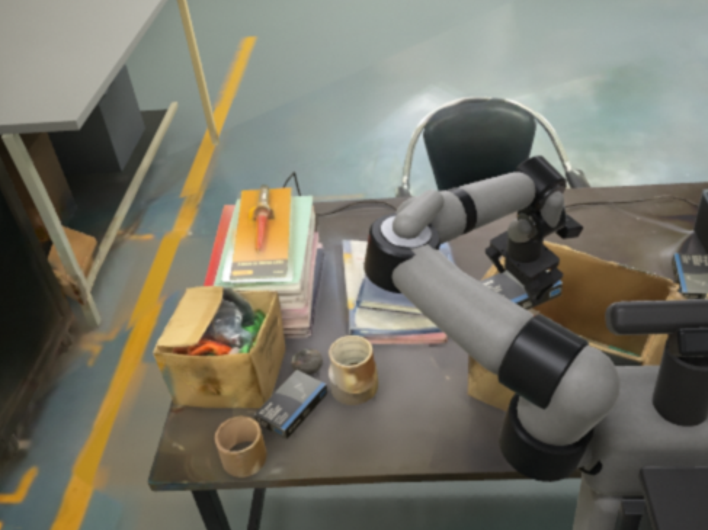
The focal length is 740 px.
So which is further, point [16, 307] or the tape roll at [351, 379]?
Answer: point [16, 307]
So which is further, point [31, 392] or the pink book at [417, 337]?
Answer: point [31, 392]
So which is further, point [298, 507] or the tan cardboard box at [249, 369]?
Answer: point [298, 507]
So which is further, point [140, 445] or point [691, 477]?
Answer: point [140, 445]
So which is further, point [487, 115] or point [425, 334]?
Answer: point [487, 115]
